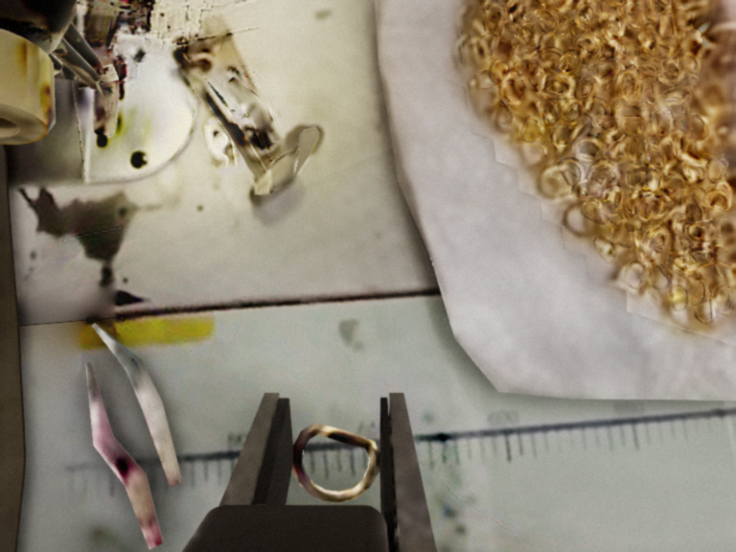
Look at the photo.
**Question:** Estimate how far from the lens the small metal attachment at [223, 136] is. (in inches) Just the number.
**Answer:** 8.1

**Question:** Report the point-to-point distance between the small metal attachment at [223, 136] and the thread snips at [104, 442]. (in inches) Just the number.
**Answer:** 4.9

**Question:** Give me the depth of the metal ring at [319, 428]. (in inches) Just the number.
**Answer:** 5.9

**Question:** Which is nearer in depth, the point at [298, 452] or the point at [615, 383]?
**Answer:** point at [298, 452]

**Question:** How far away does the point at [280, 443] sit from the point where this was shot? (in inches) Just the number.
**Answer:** 5.0

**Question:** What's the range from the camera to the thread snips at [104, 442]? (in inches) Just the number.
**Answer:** 7.3

